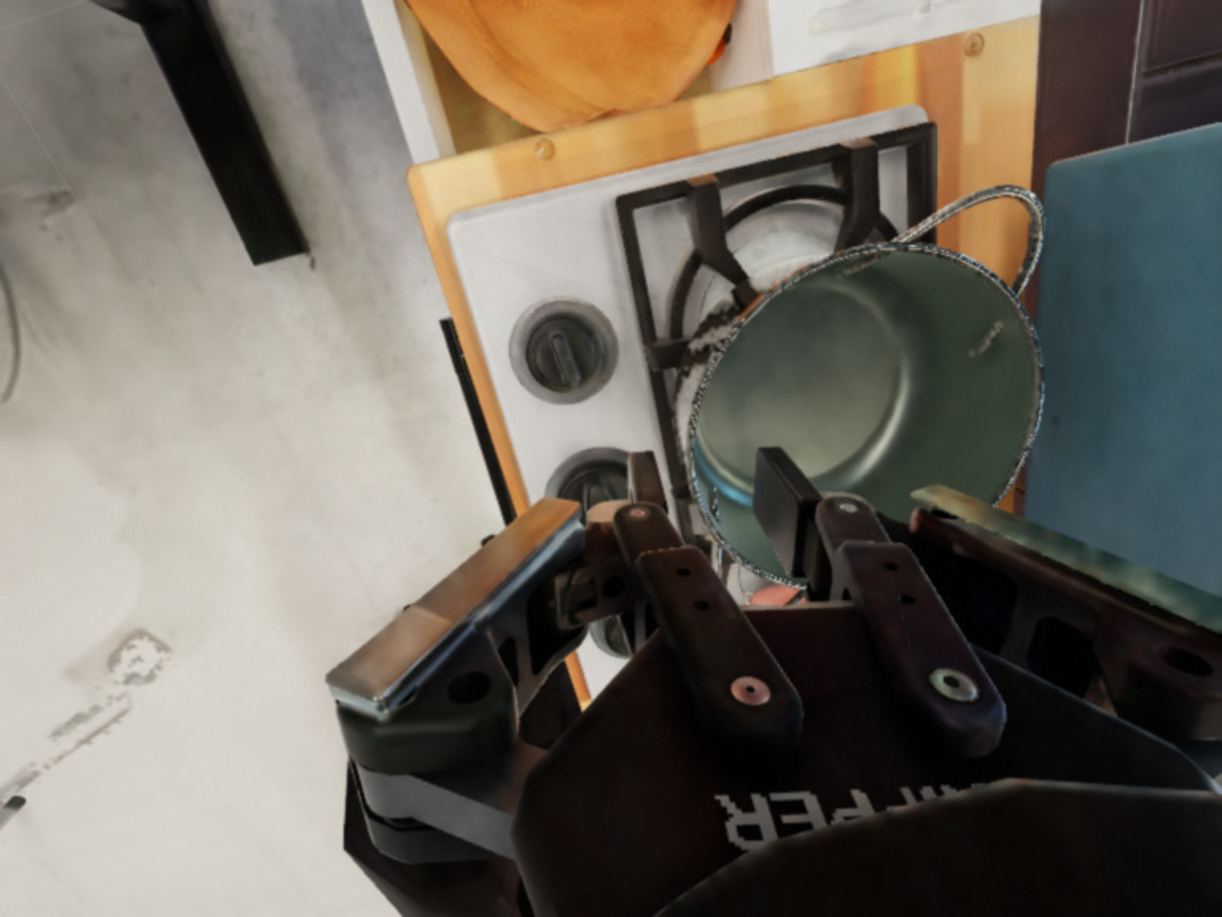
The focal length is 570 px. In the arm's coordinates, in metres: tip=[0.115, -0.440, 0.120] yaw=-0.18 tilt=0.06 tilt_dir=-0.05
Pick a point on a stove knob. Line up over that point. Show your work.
Stove knob: at (556, 360)
Spot straight below the gripper: (647, 381)
Error right in the picture ~ -0.043 m
Error up in the picture ~ 0.014 m
Picture right, in the arm's axes = (cos(yaw), sin(yaw)) = (cos(-0.18), sin(-0.18)) = (0.984, -0.179)
Picture up, in the arm's axes = (-sin(yaw), cos(yaw)) = (0.179, 0.984)
Move = error right * picture right + error up * picture up = -0.043 * (0.984, -0.179) + 0.014 * (0.179, 0.984) = (-0.040, 0.021) m
New position = tip + move = (0.115, -0.440) + (-0.040, 0.021) = (0.075, -0.419) m
Distance to move = sqrt((-0.040)**2 + 0.021**2) = 0.045 m
Lined up before moving (within 0.02 m)? 0.045 >= 0.02, so no
